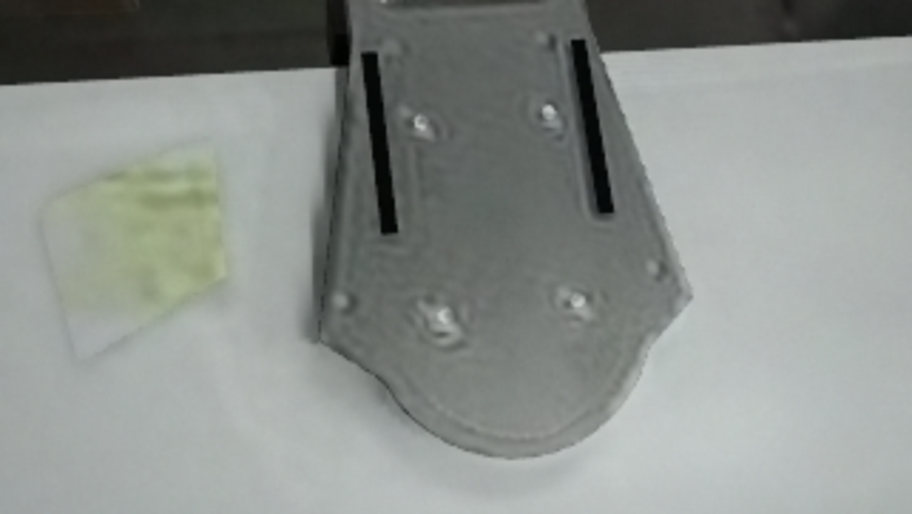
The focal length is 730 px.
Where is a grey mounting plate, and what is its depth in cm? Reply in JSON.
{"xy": [538, 171], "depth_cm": 37.4}
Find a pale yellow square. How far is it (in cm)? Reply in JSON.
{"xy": [109, 248], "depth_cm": 35.7}
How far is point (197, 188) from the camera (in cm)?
36.8
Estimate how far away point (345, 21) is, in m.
0.396
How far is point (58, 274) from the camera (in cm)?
35.2
